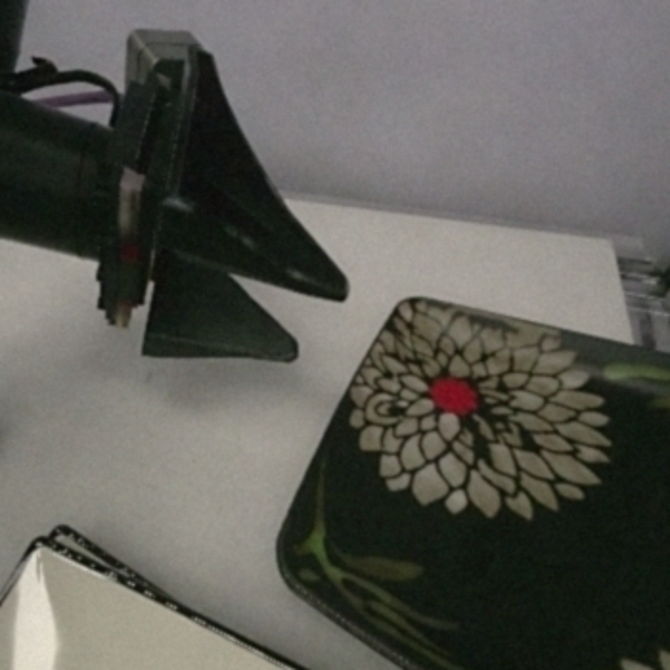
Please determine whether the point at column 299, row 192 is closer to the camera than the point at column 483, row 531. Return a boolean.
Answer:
false
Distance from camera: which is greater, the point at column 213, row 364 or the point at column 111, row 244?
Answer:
the point at column 213, row 364
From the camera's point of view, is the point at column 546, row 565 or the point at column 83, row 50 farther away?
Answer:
the point at column 83, row 50
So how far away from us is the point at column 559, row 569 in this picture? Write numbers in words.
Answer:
seventeen centimetres
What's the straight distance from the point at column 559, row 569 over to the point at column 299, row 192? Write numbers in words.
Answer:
forty-three centimetres
